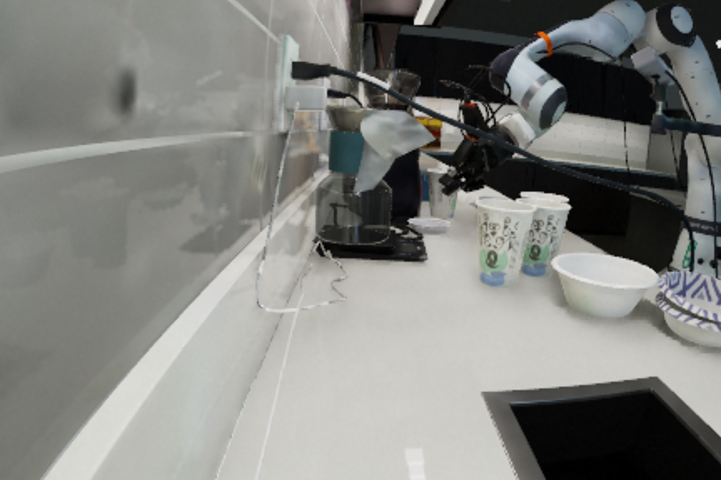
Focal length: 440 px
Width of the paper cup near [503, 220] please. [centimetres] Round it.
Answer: 7cm.
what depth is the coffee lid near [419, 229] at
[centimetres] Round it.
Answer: 91cm.
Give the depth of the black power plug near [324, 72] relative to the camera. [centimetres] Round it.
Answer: 49cm.
